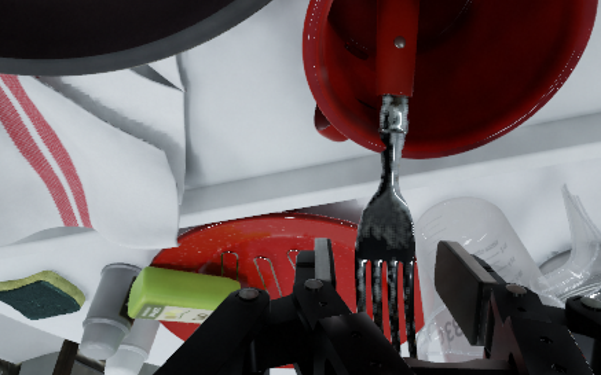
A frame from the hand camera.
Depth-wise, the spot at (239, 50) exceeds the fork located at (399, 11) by 2.4 inches.
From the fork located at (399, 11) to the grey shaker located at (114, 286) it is 12.7 inches.
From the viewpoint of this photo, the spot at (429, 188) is 11.5 inches away.
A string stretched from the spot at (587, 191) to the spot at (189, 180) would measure 11.3 inches.
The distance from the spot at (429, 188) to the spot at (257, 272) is 6.7 inches.
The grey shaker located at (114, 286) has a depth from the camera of 13.9 inches.
